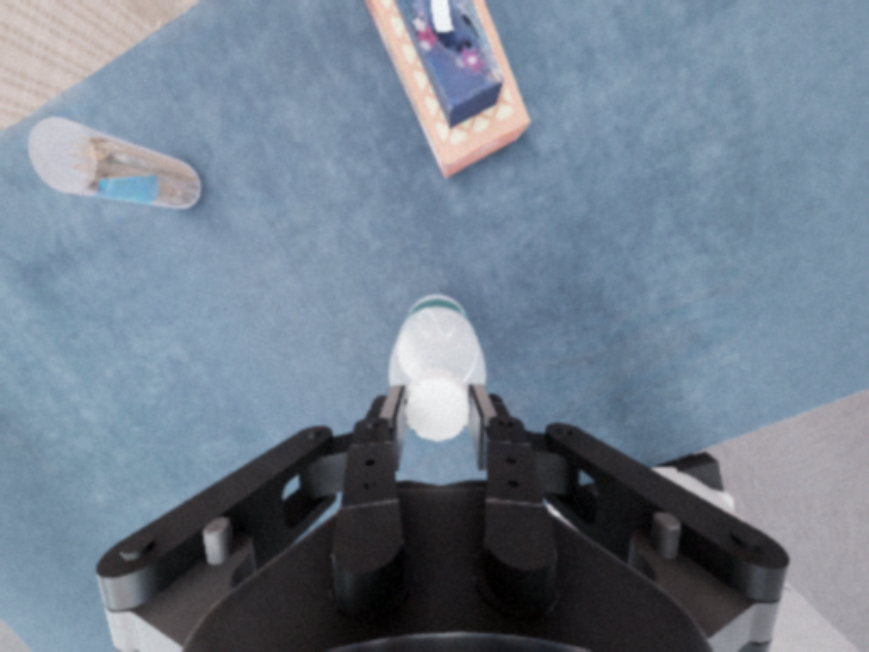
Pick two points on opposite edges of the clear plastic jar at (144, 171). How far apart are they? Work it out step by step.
Physical span ≈ 5.2 cm
Endpoints: (140, 203), (148, 149)
Span in the image = √((148 - 140)² + (203 - 149)²) = 55 px
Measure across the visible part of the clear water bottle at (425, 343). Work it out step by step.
Physical span ≈ 5.3 cm
Endpoints: (393, 345), (478, 340)
Span in the image = √((478 - 393)² + (345 - 340)²) = 85 px
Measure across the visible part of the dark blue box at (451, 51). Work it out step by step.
Physical span ≈ 5.4 cm
Endpoints: (422, 64), (486, 36)
Span in the image = √((486 - 422)² + (64 - 36)²) = 70 px
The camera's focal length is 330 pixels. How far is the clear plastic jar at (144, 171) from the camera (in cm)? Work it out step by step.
Distance = focal length × physical span / span in the image = 330 × 5.2 / 55 = 31.2 cm
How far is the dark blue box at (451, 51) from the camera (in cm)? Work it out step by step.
Distance = focal length × physical span / span in the image = 330 × 5.4 / 70 = 25.5 cm
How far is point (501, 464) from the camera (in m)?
0.082
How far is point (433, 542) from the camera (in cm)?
6.7
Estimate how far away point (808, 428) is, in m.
1.198
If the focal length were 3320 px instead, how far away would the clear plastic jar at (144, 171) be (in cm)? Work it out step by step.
Distance = focal length × physical span / span in the image = 3320 × 5.2 / 55 = 313.9 cm
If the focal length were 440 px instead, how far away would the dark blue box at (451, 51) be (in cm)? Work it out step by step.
Distance = focal length × physical span / span in the image = 440 × 5.4 / 70 = 33.9 cm
